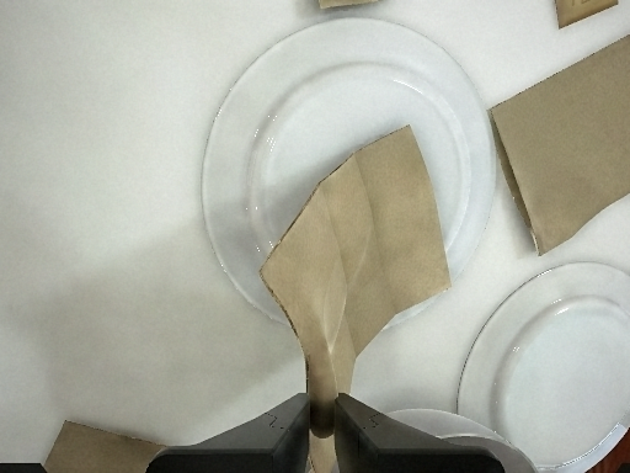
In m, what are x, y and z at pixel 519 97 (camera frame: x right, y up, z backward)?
(0.130, 0.088, -0.332)

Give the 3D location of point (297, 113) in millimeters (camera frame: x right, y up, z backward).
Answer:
(-9, 65, -277)

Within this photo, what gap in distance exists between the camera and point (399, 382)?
0.353 metres

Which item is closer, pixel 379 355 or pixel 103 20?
pixel 103 20

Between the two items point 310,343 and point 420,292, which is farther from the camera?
point 420,292

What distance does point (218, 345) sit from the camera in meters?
0.305

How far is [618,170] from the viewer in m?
0.371

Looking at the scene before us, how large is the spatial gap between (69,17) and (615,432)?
483mm

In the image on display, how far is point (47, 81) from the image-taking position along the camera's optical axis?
0.814 ft

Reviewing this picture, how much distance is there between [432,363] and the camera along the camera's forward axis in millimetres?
358

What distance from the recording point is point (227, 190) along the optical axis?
282mm

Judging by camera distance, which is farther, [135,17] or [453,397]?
[453,397]

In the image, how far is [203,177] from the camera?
10.99 inches

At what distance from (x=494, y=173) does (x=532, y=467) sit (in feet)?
0.596

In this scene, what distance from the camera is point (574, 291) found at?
0.378 metres

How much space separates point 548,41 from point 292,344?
0.251m

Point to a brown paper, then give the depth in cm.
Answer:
[342, 237], 26.0 cm

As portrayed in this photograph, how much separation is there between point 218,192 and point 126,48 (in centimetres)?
8.4
